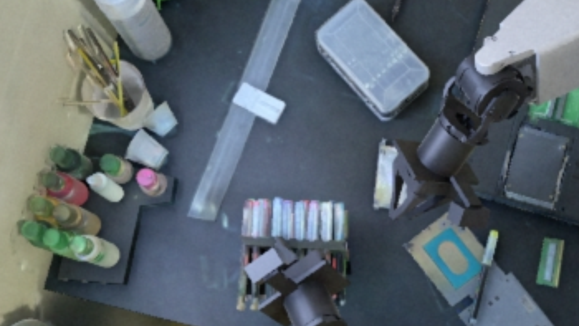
(1) wondering how long the lidded parts box near (366, 65) is
[centimetres]
Solution: Around 17.4 cm.
(2) In the real world, how wide is the lidded parts box near (366, 65), in centimetres?
Solution: Around 10.2 cm.
